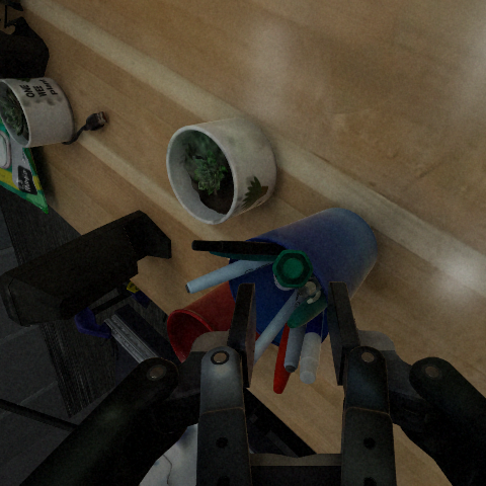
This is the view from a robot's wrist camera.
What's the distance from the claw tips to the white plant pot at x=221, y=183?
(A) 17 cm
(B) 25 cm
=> (A)
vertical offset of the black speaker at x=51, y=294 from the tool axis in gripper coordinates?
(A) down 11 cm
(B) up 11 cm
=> (A)
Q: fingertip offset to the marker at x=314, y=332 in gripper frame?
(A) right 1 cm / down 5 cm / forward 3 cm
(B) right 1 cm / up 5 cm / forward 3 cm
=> (A)
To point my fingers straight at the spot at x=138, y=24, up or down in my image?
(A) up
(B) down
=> (A)
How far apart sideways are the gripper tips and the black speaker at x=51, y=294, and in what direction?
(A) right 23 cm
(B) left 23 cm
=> (B)
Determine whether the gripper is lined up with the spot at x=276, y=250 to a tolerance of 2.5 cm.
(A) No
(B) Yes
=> (B)
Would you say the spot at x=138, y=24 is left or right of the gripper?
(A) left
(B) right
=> (A)
